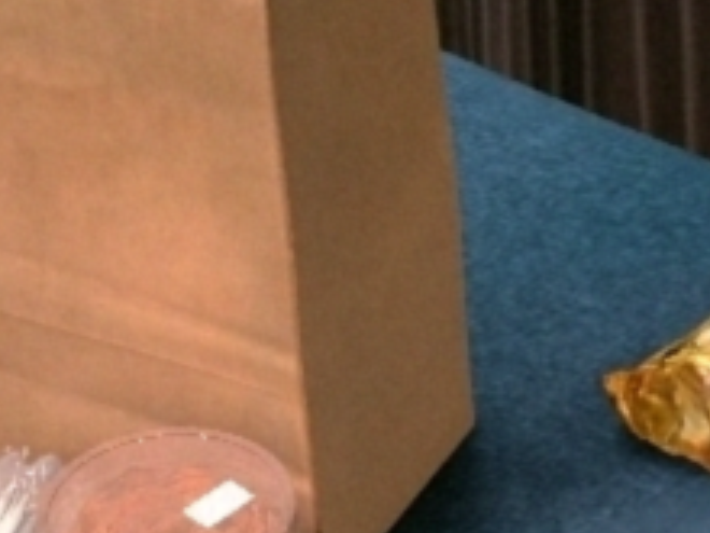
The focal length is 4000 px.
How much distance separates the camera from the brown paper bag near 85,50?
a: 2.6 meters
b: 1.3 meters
b: 1.3 meters
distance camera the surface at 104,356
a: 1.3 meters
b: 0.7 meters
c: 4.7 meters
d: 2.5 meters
a: 1.3 meters
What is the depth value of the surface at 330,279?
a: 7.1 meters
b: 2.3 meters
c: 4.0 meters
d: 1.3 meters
d: 1.3 meters
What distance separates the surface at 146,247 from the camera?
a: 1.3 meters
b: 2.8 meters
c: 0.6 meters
a: 1.3 meters
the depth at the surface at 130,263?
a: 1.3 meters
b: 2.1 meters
a: 1.3 meters
